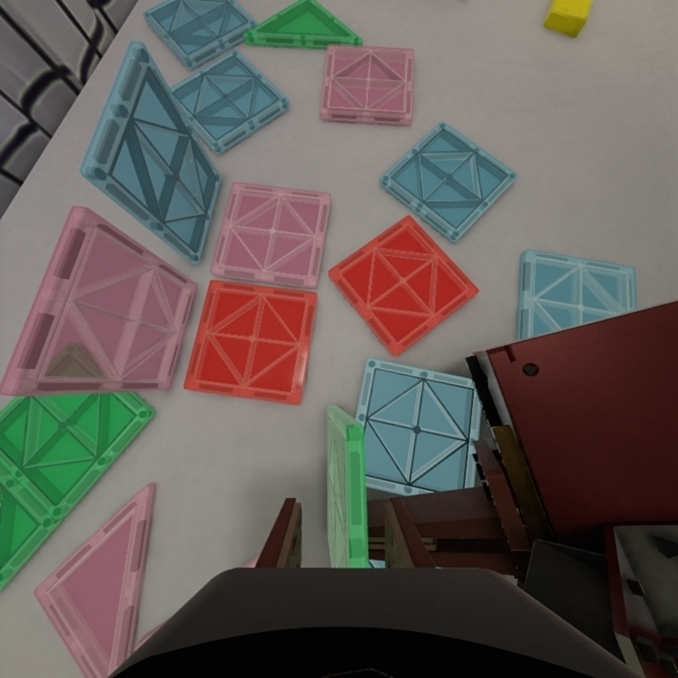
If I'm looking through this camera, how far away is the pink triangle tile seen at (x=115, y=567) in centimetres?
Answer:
12.8
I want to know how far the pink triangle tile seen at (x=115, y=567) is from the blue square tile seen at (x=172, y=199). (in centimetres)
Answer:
20.9
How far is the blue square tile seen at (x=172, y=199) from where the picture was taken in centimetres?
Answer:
13.7
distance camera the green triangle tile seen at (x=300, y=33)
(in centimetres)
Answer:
20.3
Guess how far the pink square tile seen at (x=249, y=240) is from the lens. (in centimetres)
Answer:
16.5
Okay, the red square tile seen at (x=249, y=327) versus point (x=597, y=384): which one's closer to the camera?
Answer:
point (x=597, y=384)
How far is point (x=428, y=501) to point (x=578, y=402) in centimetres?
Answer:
7.6
